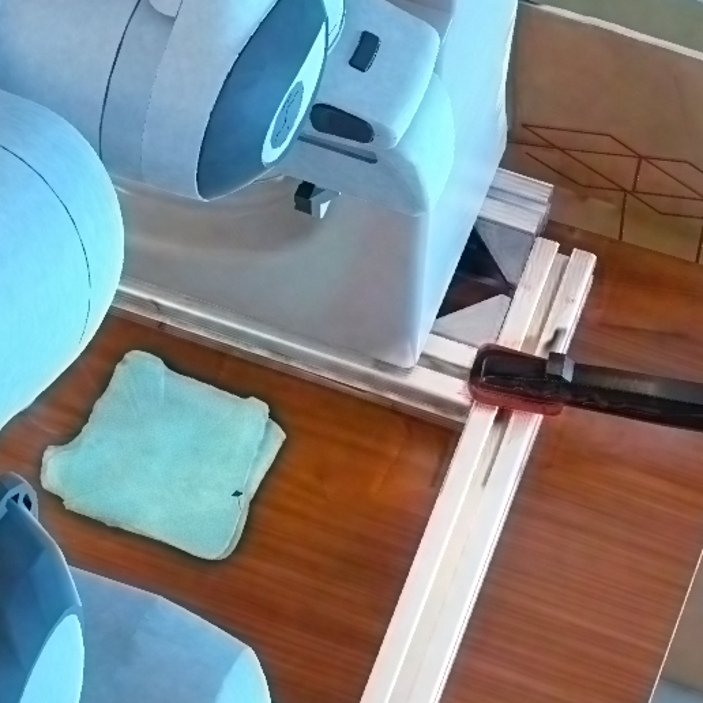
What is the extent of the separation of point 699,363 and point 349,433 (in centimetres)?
22.1

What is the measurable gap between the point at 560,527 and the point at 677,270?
7.67 inches

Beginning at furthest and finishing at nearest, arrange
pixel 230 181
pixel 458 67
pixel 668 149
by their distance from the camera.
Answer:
1. pixel 668 149
2. pixel 458 67
3. pixel 230 181

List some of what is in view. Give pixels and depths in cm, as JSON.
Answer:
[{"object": "turquoise folded towel", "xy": [203, 467], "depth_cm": 183.2}]

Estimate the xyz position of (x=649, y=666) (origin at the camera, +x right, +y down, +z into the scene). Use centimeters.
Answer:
(17.4, 18.4, 178.3)

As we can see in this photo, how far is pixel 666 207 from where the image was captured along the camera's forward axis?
1945 mm

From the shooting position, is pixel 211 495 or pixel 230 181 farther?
pixel 211 495

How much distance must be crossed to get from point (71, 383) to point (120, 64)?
588 millimetres

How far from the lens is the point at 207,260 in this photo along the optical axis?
1802 mm

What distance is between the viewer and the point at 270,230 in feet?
5.817

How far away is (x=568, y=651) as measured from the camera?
1.787 m

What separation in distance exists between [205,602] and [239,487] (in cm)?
7.4

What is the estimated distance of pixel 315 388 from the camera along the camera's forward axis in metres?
1.868

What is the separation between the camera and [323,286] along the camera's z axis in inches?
69.95

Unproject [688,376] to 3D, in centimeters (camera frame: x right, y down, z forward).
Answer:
(20.7, 1.6, 187.4)

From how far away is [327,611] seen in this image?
70.80 inches

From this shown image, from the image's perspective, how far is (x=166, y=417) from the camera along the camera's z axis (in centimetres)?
184.8

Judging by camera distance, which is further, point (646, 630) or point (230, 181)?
point (646, 630)
